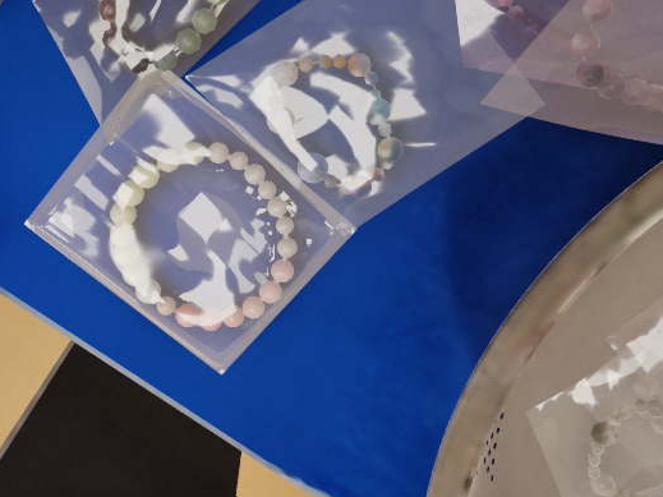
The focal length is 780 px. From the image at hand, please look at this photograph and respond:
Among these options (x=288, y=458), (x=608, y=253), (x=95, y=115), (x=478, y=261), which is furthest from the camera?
(x=288, y=458)

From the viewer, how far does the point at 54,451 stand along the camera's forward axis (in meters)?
0.425

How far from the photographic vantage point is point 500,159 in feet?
0.877

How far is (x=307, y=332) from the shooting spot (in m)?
0.285

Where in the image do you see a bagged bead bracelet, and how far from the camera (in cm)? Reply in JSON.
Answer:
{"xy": [373, 114], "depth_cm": 25.3}

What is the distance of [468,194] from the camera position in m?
0.271

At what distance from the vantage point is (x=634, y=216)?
7.59 inches

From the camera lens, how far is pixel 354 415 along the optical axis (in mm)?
296

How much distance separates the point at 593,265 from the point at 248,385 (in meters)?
0.142

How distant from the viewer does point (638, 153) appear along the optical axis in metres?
0.269

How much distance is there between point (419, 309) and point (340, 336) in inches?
1.19

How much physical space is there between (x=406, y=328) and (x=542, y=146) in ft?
0.259

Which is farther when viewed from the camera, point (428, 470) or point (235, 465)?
point (235, 465)

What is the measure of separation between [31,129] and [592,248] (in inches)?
7.09

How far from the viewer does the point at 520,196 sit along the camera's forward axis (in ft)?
0.891

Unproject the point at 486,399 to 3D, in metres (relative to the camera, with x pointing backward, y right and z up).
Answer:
(-0.206, 0.040, -0.039)

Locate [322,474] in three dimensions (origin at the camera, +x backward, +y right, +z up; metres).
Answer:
(-0.304, -0.004, -0.088)

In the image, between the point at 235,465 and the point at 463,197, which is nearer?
the point at 463,197
